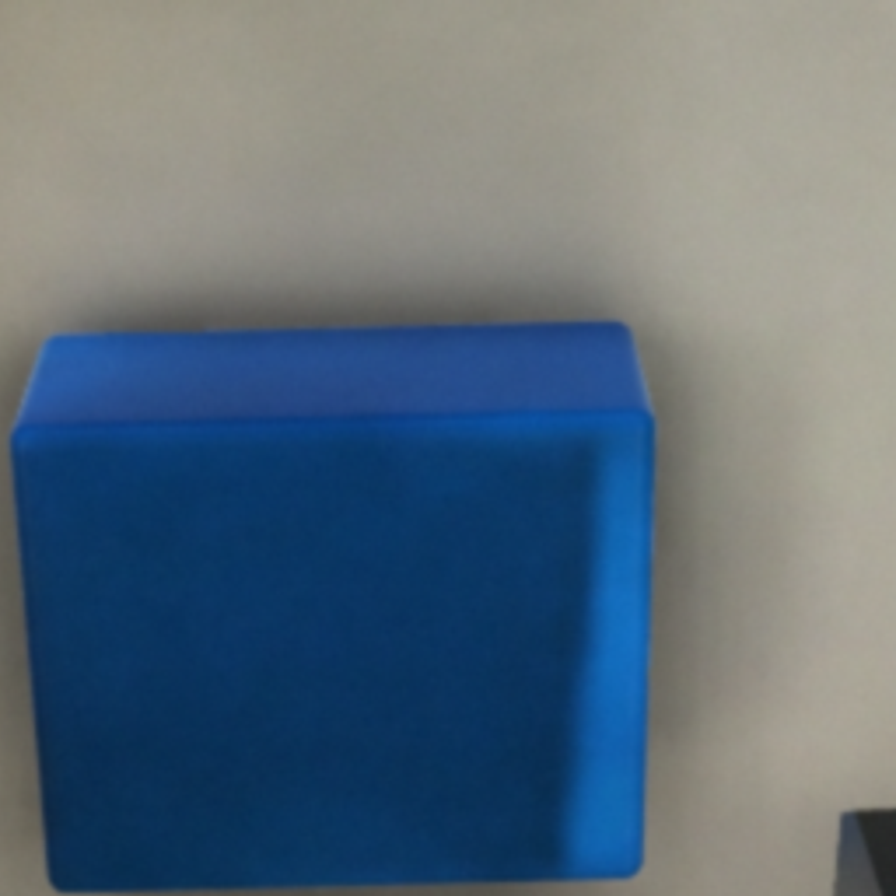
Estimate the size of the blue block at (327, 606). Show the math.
Actual size ~ 3.4 cm
Endpoints: (25, 614), (650, 599)
Apparent size = sqrt((650 - 25)**2 + (614 - 599)**2) = 625 px
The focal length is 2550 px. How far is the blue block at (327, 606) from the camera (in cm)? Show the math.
Distance from the camera = focal length * actual size / apparent size = 2550 * 3.4 / 625 = 13.9 cm
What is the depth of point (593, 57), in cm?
14.3
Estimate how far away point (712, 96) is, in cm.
14.4
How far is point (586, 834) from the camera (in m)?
0.147
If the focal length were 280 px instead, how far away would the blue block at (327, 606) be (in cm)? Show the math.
Distance from the camera = focal length * actual size / apparent size = 280 * 3.4 / 625 = 1.5 cm
